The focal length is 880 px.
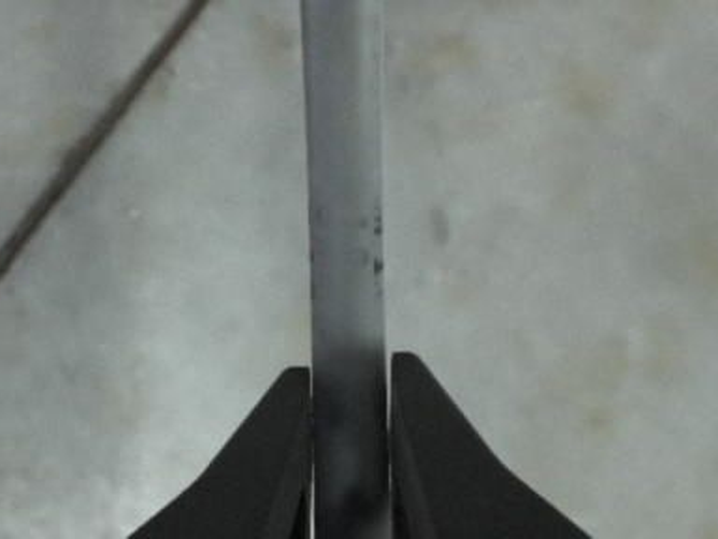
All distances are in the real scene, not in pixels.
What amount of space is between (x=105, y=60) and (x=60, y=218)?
0.04 meters

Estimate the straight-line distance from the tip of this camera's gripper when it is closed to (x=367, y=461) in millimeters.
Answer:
9

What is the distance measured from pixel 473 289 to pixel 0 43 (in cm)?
12.1

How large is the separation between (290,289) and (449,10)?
2.85 inches

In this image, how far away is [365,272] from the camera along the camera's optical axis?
10.6 cm

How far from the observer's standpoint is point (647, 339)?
0.661 ft

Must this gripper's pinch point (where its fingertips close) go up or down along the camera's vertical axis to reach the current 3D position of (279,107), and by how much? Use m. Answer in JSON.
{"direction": "up", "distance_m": 0.053}

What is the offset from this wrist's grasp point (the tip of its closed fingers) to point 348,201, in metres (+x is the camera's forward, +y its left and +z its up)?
(-0.007, 0.000, 0.025)

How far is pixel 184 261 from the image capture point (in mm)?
201

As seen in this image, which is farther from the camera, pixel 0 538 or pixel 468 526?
pixel 0 538

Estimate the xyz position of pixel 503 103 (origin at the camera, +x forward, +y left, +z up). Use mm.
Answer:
(199, -33, 37)

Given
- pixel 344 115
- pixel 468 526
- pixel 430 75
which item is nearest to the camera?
pixel 468 526

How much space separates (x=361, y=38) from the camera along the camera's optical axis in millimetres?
105

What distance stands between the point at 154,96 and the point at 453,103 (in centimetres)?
6.8

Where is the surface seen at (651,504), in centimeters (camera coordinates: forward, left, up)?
(20.3, -6.8, -5.4)

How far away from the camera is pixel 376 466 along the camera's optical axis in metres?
0.11

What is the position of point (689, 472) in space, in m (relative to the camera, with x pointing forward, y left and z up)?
(0.203, -0.076, -0.047)

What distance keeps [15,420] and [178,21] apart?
0.10 m

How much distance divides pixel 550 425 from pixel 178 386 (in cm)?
8.6

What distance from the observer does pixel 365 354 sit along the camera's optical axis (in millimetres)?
107

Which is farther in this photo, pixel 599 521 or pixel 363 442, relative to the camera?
pixel 599 521

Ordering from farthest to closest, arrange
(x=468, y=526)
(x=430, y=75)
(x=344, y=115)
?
1. (x=430, y=75)
2. (x=344, y=115)
3. (x=468, y=526)

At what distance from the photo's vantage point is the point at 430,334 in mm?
202

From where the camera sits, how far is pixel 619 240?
0.20m

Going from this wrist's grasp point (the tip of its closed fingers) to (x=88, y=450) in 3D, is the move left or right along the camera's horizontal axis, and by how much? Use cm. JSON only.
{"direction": "left", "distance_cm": 6.1}

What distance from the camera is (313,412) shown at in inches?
4.33

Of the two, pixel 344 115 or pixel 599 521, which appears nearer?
pixel 344 115
